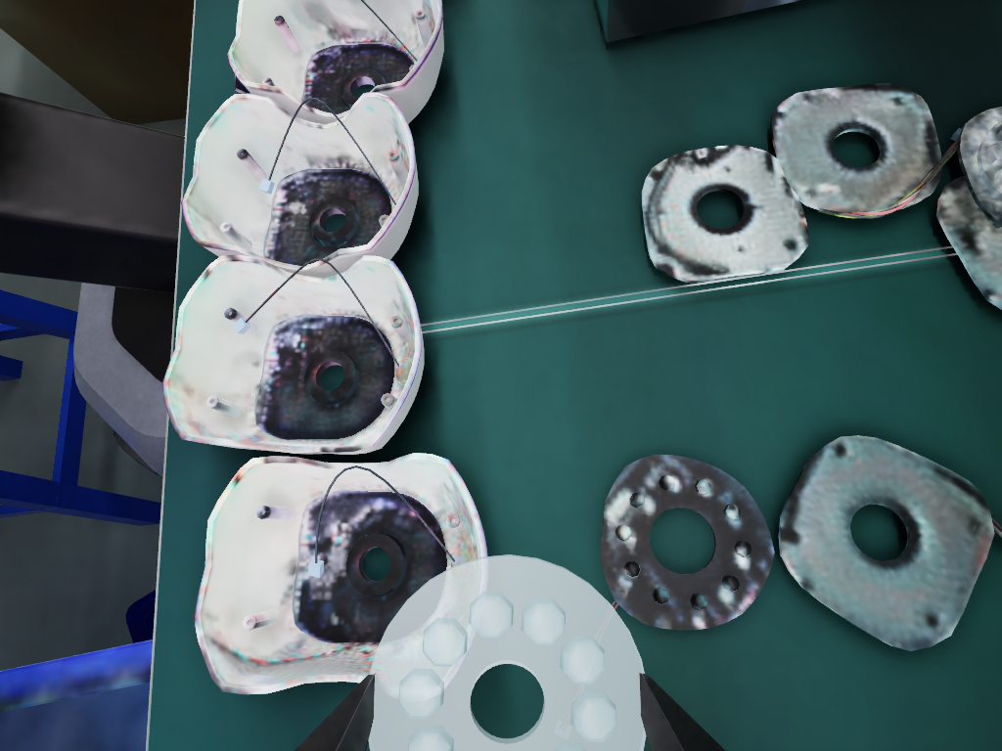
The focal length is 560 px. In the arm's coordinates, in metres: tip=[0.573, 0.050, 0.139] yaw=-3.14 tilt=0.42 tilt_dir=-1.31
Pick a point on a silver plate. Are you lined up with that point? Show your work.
Silver plate: at (729, 170)
Spot straight below the gripper: (530, 627)
Offset right in the picture ≈ 0.080 m
Offset up in the picture ≈ 0.167 m
Picture right, in the arm's axes = (cos(yaw), sin(yaw)) = (cos(-3.14), sin(-3.14)) = (-1.000, -0.002)
Picture up, in the arm's axes = (-sin(yaw), cos(yaw)) = (0.002, -1.000)
Move = offset right × picture right + offset up × picture up = 0.080 × (-1.000, -0.002) + 0.167 × (0.002, -1.000) = (-0.080, -0.167) m
New position = tip + move = (0.573, 0.050) + (-0.080, -0.167) = (0.493, -0.117) m
Distance to move = √((-0.080)² + (-0.167)²) = 0.185 m
Lined up (within 0.02 m)? 0.185 ≥ 0.02, so no
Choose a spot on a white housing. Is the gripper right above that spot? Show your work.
White housing: at (279, 614)
Spot straight below the gripper: (530, 627)
Offset right in the picture ≈ -0.083 m
Offset up in the picture ≈ 0.004 m
Picture right, in the arm's axes = (cos(yaw), sin(yaw)) = (cos(-3.14), sin(-3.14)) = (-1.000, -0.002)
Picture up, in the arm's axes = (-sin(yaw), cos(yaw)) = (0.002, -1.000)
Move = offset right × picture right + offset up × picture up = -0.083 × (-1.000, -0.002) + 0.004 × (0.002, -1.000) = (0.083, -0.004) m
New position = tip + move = (0.573, 0.050) + (0.083, -0.004) = (0.656, 0.046) m
Distance to move = √(0.083² + (-0.004)²) = 0.083 m
Lined up (within 0.02 m)? 0.083 ≥ 0.02, so no
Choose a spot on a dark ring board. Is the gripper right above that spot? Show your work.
Dark ring board: at (705, 587)
Spot straight below the gripper: (530, 627)
Offset right in the picture ≈ 0.057 m
Offset up in the picture ≈ 0.013 m
Picture right, in the arm's axes = (cos(yaw), sin(yaw)) = (cos(-3.14), sin(-3.14)) = (-1.000, -0.002)
Picture up, in the arm's axes = (-sin(yaw), cos(yaw)) = (0.002, -1.000)
Move = offset right × picture right + offset up × picture up = 0.057 × (-1.000, -0.002) + 0.013 × (0.002, -1.000) = (-0.057, -0.013) m
New position = tip + move = (0.573, 0.050) + (-0.057, -0.013) = (0.516, 0.037) m
Distance to move = √((-0.057)² + (-0.013)²) = 0.058 m
Lined up (within 0.02 m)? 0.058 ≥ 0.02, so no
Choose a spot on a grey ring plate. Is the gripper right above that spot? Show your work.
Grey ring plate: at (933, 509)
Spot straight below the gripper: (530, 627)
Offset right in the picture ≈ 0.128 m
Offset up in the picture ≈ 0.038 m
Picture right, in the arm's axes = (cos(yaw), sin(yaw)) = (cos(-3.14), sin(-3.14)) = (-1.000, -0.002)
Picture up, in the arm's axes = (-sin(yaw), cos(yaw)) = (0.002, -1.000)
Move = offset right × picture right + offset up × picture up = 0.128 × (-1.000, -0.002) + 0.038 × (0.002, -1.000) = (-0.128, -0.038) m
New position = tip + move = (0.573, 0.050) + (-0.128, -0.038) = (0.445, 0.012) m
Distance to move = √((-0.128)² + (-0.038)²) = 0.134 m
Lined up (within 0.02 m)? 0.134 ≥ 0.02, so no
